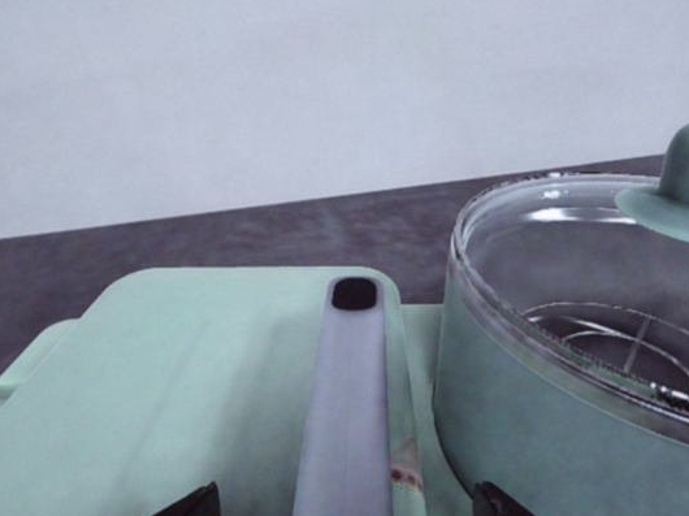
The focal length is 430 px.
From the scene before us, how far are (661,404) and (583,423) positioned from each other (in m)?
0.02

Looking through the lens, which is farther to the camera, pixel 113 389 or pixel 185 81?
pixel 185 81

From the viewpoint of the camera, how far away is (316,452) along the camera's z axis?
100 mm

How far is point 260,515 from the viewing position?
123 mm

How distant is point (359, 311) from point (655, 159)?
75.5cm

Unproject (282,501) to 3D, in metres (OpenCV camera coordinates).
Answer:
(-0.019, 0.076, 0.126)

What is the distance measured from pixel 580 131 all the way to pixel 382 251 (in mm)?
419

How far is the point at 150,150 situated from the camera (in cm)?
50.0

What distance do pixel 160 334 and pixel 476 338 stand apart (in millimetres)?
145

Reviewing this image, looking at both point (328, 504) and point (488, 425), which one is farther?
point (488, 425)

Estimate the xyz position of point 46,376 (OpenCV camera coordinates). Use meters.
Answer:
(-0.123, 0.051, 0.181)

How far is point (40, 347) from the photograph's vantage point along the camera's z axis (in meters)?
0.21

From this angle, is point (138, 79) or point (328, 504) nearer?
point (328, 504)

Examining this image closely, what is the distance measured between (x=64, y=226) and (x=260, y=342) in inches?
16.96

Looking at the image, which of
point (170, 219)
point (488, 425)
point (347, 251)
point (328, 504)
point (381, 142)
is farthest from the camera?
point (381, 142)

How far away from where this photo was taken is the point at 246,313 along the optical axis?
212 mm

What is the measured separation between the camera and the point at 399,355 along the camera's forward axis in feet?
0.60

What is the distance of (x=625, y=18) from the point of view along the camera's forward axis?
1.905 feet

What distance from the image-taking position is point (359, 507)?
8.6cm

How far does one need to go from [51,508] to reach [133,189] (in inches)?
17.32

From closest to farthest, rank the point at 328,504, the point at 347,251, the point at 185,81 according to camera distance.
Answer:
1. the point at 328,504
2. the point at 347,251
3. the point at 185,81

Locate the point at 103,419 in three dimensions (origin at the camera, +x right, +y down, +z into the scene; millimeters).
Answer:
(-89, 61, 159)

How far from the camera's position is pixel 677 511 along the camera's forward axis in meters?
0.10
